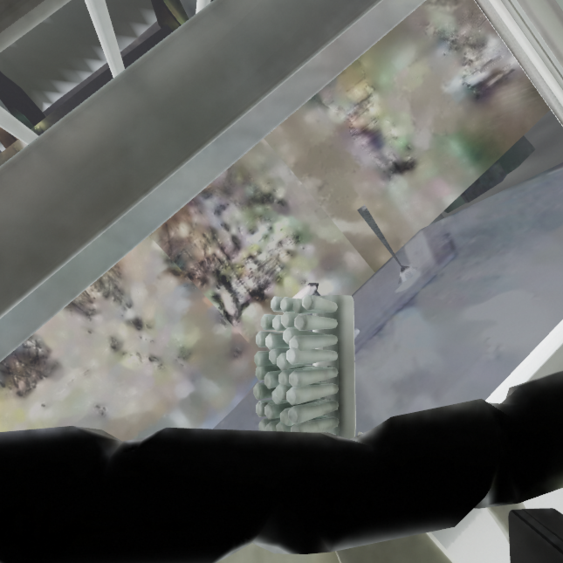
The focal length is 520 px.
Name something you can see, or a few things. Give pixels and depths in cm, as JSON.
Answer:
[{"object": "brush", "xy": [303, 389], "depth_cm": 18.6}]

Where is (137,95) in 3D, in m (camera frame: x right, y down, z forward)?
(-0.033, -0.042, 0.118)

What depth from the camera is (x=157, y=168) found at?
12.0cm

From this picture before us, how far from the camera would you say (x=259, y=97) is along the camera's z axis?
4.85 inches

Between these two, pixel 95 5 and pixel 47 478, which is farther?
pixel 95 5

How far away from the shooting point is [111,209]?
0.118 m

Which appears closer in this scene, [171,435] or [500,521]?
[171,435]

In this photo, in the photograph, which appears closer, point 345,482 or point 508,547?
point 345,482

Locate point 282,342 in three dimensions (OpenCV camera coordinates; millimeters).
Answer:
(0, 23, 196)

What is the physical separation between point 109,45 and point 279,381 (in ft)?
0.417

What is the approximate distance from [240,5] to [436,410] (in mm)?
106

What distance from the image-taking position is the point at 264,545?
0.047 m

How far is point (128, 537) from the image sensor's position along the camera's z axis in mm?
40

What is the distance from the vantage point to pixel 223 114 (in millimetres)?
122

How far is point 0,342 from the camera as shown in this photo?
0.273 metres

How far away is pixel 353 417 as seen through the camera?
0.208m

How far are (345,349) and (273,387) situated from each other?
3.2 centimetres
